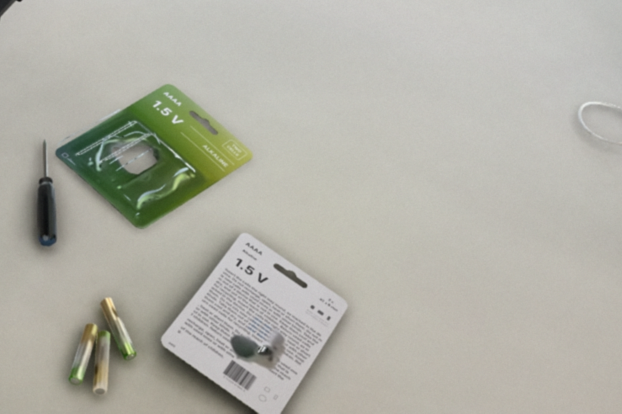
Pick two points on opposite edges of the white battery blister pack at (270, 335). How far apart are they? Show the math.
True size ≈ 8.1 cm
Opposite edges: (200, 287), (312, 364)
Size in pixels = √((312 − 200)² + (364 − 287)²) = 136 px
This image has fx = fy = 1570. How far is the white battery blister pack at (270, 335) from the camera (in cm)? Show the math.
Depth = focal length × true size / size in pixels = 1570 × 8.1 / 136 = 93.5 cm
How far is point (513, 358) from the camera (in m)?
1.005
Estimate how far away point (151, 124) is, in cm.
105.1
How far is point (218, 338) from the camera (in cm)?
92.1
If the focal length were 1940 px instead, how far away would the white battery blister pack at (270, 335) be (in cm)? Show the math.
Depth = focal length × true size / size in pixels = 1940 × 8.1 / 136 = 115.5 cm
